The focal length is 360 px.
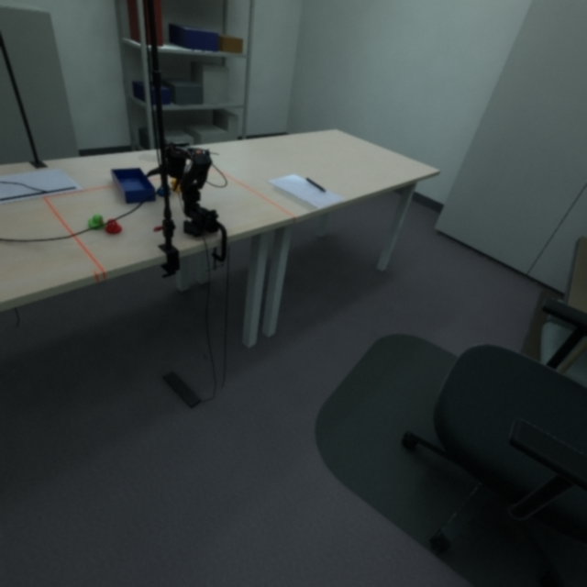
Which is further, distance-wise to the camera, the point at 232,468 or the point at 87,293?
the point at 87,293

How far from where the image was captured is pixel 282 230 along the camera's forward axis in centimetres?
150.4

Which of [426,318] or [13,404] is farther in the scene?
[426,318]

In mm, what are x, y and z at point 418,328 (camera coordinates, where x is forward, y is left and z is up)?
(2109, -724, -204)

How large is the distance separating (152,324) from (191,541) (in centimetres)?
100.6

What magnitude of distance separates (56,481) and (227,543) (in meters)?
0.60

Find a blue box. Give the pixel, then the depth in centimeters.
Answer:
(137, 188), 132.2 centimeters

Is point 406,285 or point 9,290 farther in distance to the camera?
point 406,285

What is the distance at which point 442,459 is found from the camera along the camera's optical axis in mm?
1474

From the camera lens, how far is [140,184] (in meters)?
1.35

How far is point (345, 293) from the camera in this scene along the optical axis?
2.28 m

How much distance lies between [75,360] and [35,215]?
29.39 inches

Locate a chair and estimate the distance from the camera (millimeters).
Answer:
(537, 455), 781 millimeters

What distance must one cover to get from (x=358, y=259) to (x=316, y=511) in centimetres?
174.4

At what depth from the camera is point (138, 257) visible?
3.273 feet

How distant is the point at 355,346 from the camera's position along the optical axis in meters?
1.92

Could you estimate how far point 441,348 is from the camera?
2.00 metres

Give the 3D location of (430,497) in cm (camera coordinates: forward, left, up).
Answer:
(134.4, -50.6, -75.2)

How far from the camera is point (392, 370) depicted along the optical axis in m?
1.82

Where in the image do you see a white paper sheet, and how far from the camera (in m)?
(315,195), 1.517 m
